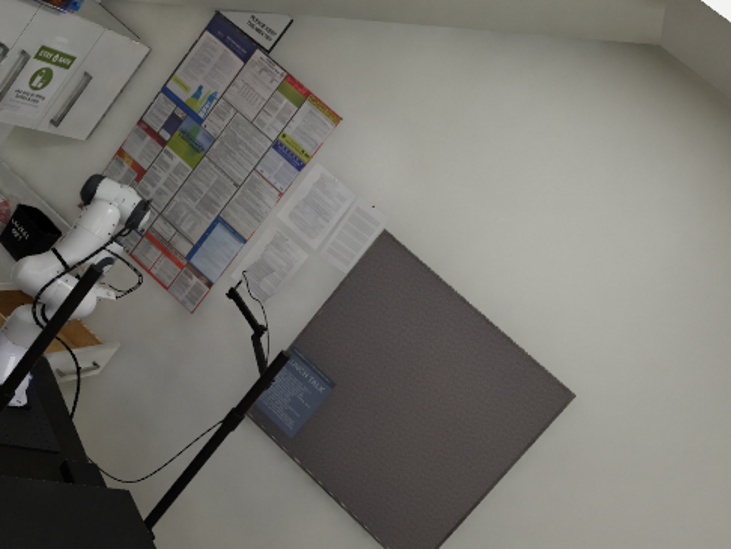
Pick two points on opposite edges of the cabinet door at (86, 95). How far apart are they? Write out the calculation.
Physical span ≈ 45.8 cm
Endpoints: (60, 135), (127, 37)
Apparent span = √((127 − 60)² + (135 − 37)²) = 119 px
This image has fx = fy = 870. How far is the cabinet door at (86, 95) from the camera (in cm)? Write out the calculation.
Distance = focal length × physical span ÷ apparent span = 870 × 45.8 ÷ 119 = 334.8 cm
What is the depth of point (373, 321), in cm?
319.4
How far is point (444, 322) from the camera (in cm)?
312.4
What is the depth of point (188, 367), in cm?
340.5
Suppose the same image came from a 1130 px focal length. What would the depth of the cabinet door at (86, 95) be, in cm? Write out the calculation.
Distance = focal length × physical span ÷ apparent span = 1130 × 45.8 ÷ 119 = 434.9 cm
